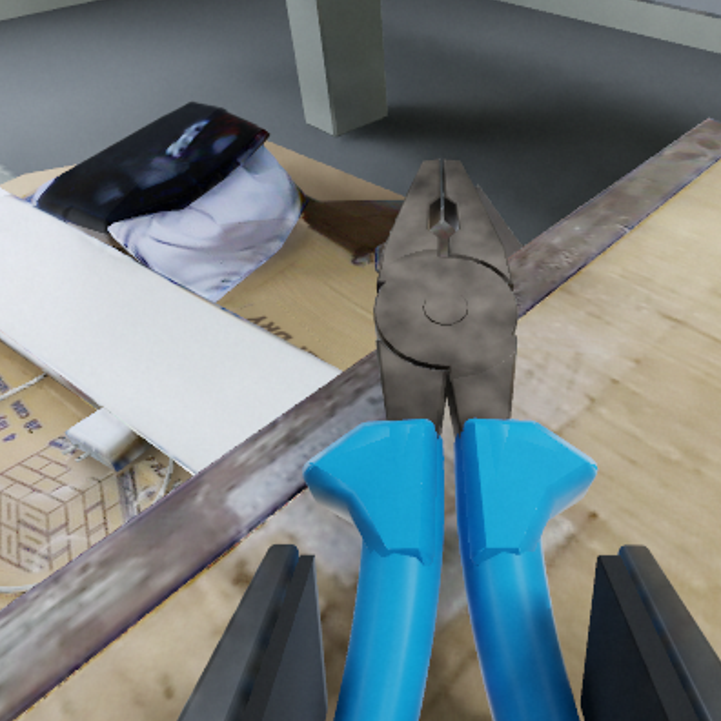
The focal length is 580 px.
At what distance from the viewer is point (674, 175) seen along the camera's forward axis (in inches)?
9.18

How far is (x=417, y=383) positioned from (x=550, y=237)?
124mm

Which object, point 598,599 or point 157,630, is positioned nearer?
point 598,599

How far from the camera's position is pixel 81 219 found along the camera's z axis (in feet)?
2.099

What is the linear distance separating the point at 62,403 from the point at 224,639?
50.0cm

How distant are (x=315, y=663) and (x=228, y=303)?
1.744 feet

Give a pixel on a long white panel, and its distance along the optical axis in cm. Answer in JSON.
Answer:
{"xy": [79, 319], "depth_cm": 54.6}

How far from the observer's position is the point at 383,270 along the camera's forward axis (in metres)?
0.129

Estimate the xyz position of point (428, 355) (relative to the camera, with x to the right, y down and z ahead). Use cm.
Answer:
(1.5, -0.1, 11.4)

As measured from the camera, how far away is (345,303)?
1.883 feet

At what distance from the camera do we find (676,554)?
11.7 cm

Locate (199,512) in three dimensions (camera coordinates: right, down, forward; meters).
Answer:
(-0.036, 0.036, 0.140)

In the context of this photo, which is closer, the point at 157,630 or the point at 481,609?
the point at 481,609

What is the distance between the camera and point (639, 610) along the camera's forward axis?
2.51 inches

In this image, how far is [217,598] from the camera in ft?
0.407

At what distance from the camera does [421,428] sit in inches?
4.06

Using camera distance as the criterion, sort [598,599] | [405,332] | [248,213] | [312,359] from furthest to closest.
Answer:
[248,213], [312,359], [405,332], [598,599]

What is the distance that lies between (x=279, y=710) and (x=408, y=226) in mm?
104

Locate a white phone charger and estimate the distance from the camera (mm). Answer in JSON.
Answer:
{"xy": [117, 436], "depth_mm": 448}
